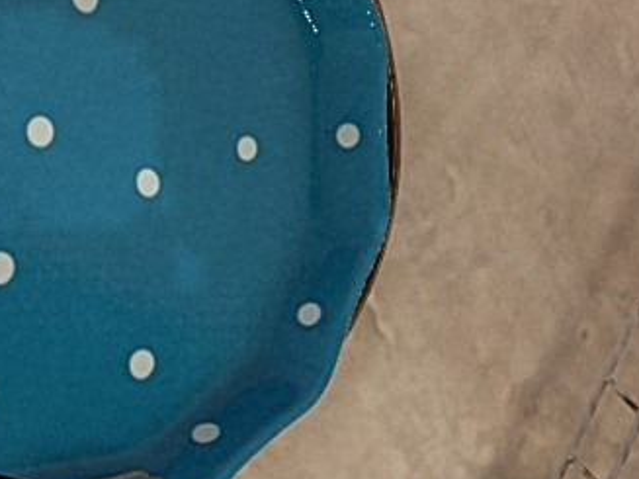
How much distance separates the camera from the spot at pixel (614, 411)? 52 centimetres.
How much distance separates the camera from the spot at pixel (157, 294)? 37 centimetres.
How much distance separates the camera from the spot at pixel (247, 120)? 39 centimetres.
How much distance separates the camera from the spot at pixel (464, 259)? 47 centimetres.
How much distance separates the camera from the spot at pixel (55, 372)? 35 centimetres.
